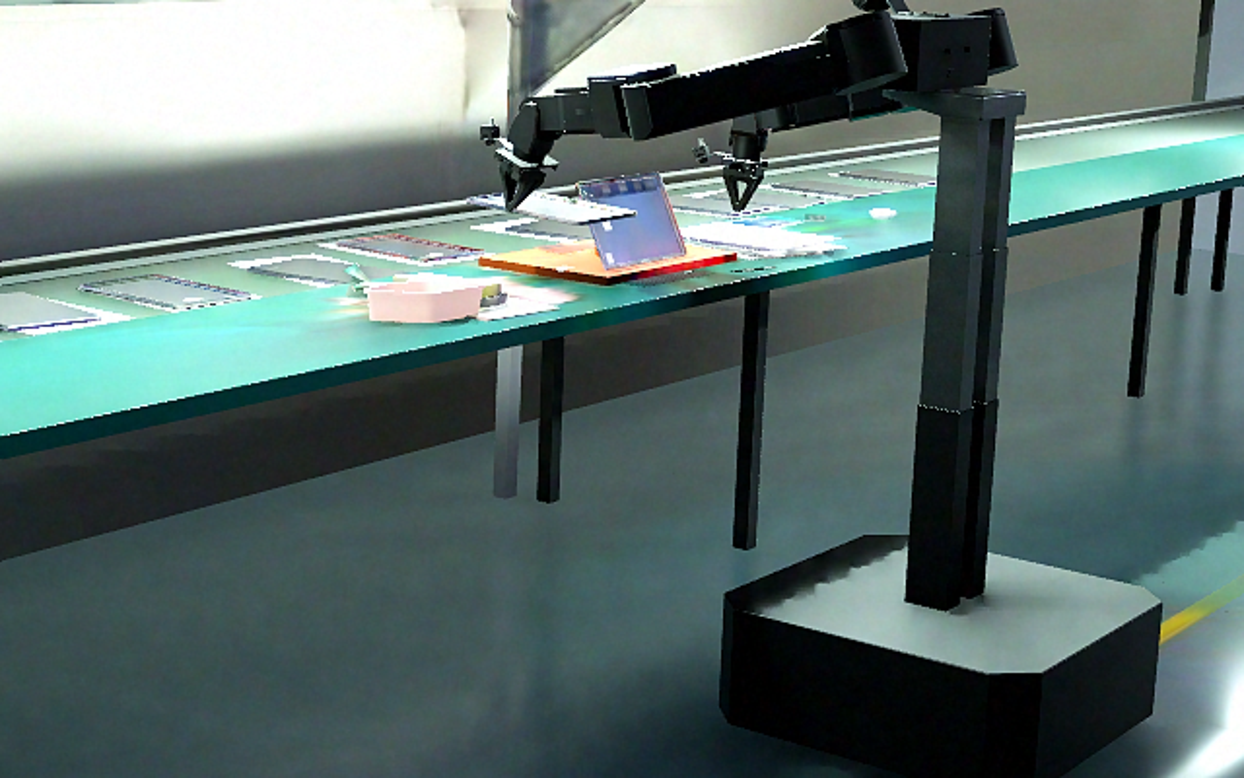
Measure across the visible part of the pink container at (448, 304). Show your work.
Physical size ≈ 18.8 cm
Edge pixels: (367, 301), (480, 301)
Apparent size = 480 - 367 = 113 px
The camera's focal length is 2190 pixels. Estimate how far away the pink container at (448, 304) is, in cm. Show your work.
Depth = focal length · physical size / apparent size = 2190 · 18.8 / 113 = 364.4 cm
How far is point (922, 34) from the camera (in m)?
3.546
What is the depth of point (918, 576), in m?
3.764
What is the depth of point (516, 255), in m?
4.055
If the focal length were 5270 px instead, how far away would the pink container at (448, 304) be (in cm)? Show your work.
Depth = focal length · physical size / apparent size = 5270 · 18.8 / 113 = 876.8 cm
